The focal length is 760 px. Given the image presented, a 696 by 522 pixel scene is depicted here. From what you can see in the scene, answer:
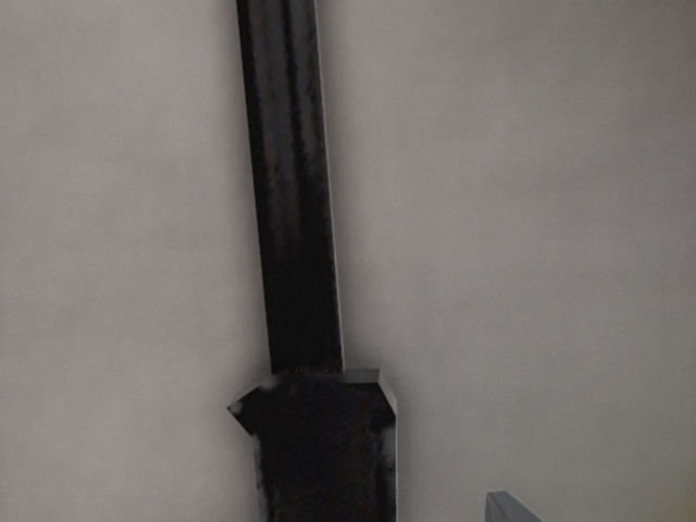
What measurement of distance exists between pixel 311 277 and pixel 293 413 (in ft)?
0.092

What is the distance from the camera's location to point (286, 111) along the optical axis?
0.152m

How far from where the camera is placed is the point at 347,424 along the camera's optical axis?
0.156 metres

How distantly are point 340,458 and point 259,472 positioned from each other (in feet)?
0.057

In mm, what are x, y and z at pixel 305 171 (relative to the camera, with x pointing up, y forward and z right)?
(18, 154, -9)

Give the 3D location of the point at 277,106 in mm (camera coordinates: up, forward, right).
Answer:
(31, 152, -14)

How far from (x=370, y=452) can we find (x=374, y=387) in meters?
0.014

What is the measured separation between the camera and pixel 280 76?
0.496ft

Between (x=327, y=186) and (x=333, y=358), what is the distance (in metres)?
0.036

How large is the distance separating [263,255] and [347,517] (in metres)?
0.058

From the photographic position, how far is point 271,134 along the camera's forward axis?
0.153 m

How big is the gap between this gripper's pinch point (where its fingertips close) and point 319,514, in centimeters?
4.9

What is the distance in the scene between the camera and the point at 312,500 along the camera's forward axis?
0.523 ft

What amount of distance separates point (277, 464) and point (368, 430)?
21mm

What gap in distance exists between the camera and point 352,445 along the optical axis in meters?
0.156

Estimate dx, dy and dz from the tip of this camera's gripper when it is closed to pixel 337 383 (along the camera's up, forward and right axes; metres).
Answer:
(0.017, 0.042, 0.002)

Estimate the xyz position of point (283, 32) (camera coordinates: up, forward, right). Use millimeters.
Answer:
(45, 150, -13)

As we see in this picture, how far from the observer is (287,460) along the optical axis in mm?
158

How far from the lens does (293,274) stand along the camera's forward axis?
0.157 meters

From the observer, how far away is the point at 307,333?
159 millimetres
